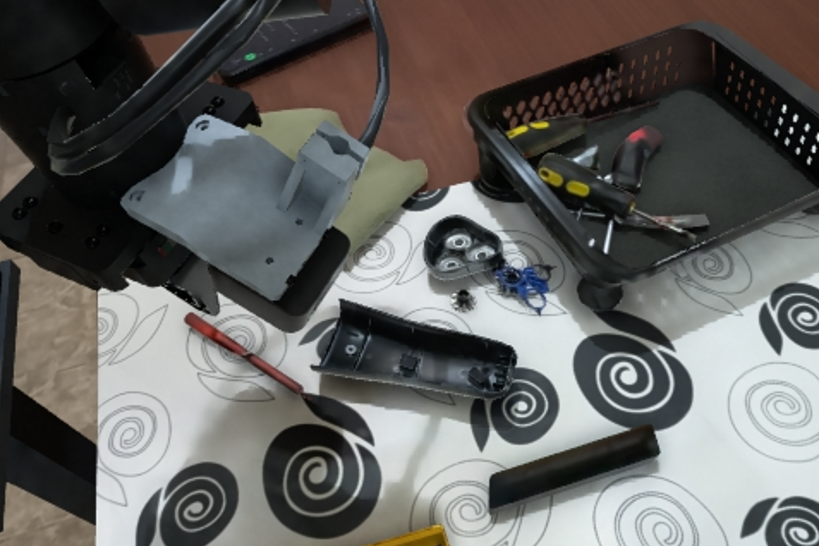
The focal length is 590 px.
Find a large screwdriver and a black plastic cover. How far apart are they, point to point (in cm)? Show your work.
Large screwdriver: pixel (596, 191), depth ≈ 42.3 cm
Black plastic cover: pixel (406, 349), depth ≈ 39.0 cm
Offset across the image ≈ 17.6 cm
Depth offset = 42.3 − 39.0 = 3.3 cm
Distance = √(offset across the image² + depth offset²) = √(17.6² + 3.3²) = 17.9 cm
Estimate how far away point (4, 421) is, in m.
0.383
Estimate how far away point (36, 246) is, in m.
0.222
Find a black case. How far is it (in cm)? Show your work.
Position in the image: (593, 469)
Opposite edges: (487, 495), (657, 440)
Apparent span = √((657 − 487)² + (495 − 440)²) = 179 px
True span ≈ 10.4 cm
Depth = focal length × true span ÷ apparent span = 590 × 10.4 ÷ 179 = 34.3 cm
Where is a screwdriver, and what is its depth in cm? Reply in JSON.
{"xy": [529, 146], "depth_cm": 45.7}
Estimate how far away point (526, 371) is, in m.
0.382
